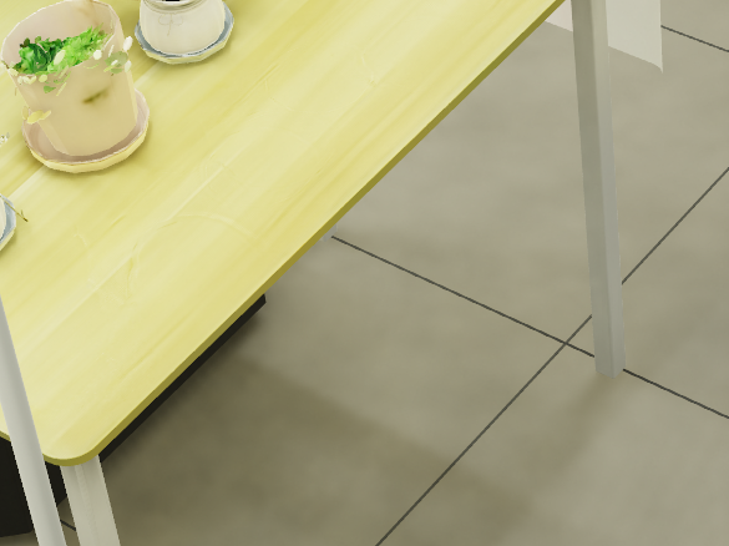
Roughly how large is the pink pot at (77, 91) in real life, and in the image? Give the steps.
Physical size ≈ 16.8 cm
Edge pixels: (43, 7), (110, 148)
Size in pixels = √((110 - 43)² + (148 - 7)²) = 156 px
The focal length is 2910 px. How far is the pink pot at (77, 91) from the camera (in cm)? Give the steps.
Distance = focal length × physical size / size in pixels = 2910 × 16.8 / 156 = 313.4 cm
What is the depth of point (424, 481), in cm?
367.7
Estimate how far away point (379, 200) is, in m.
4.061
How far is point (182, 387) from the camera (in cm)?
386.5
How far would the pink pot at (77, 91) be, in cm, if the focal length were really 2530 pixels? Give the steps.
Distance = focal length × physical size / size in pixels = 2530 × 16.8 / 156 = 272.5 cm
